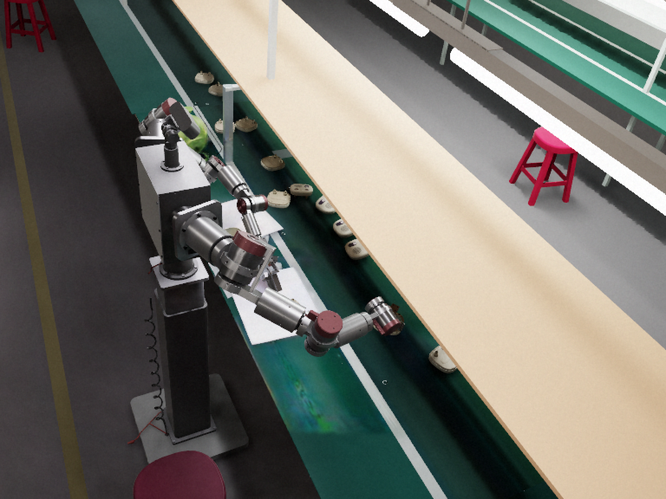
- The spot at [90, 320] is how far from the camera? Use m. Return JSON.
- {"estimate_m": 3.31}
- Is the spot at [13, 455] or is the spot at [511, 471] the farther one from the camera? Return JSON.
- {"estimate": "spot at [13, 455]"}
- What's the range from the camera to the spot at [140, 326]? Use m. Return JSON.
- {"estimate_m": 3.31}
- Quick one: depth of the spot at [40, 347]? Use m. Return JSON.
- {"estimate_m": 3.14}
